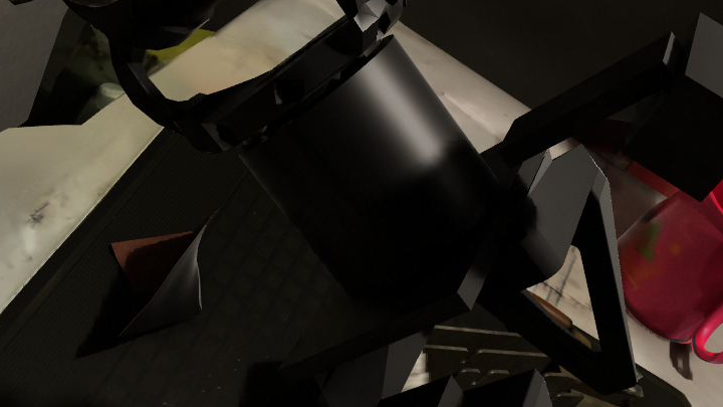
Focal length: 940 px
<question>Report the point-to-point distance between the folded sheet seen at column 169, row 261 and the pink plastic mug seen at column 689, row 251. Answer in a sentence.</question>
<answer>That's roughly 389 mm.</answer>
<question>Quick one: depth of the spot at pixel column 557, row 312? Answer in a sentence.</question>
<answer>I'd say 665 mm.</answer>
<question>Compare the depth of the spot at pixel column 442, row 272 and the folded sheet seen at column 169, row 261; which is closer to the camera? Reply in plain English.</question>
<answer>The spot at pixel column 442, row 272, by the look of it.</answer>
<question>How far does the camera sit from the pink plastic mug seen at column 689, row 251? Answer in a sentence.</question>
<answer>The pink plastic mug seen at column 689, row 251 sits about 703 mm away.</answer>
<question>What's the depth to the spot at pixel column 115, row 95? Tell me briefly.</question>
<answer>About 1363 mm.</answer>
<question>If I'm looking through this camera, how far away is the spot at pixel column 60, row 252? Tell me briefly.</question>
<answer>505 mm, roughly.</answer>
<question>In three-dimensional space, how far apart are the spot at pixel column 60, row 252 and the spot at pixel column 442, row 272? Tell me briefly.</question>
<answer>Estimated: 319 mm.</answer>
